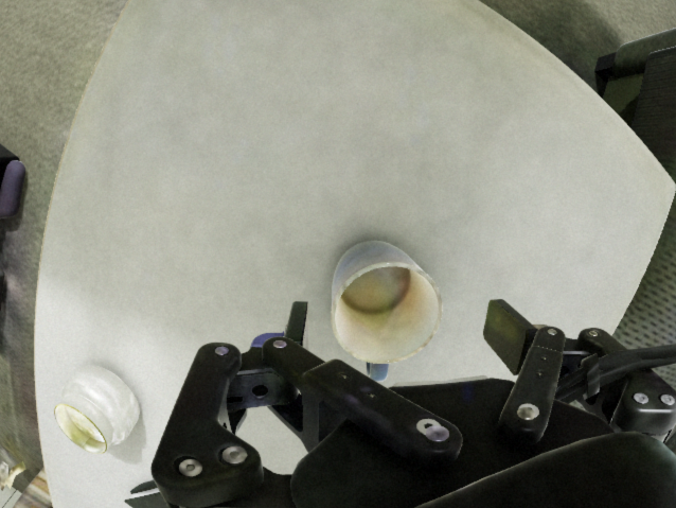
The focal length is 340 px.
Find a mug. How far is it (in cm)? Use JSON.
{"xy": [366, 294], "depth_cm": 23.6}
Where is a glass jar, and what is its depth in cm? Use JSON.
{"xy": [85, 419], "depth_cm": 21.5}
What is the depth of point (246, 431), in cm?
26.4
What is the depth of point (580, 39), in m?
0.626
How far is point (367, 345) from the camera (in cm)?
19.4
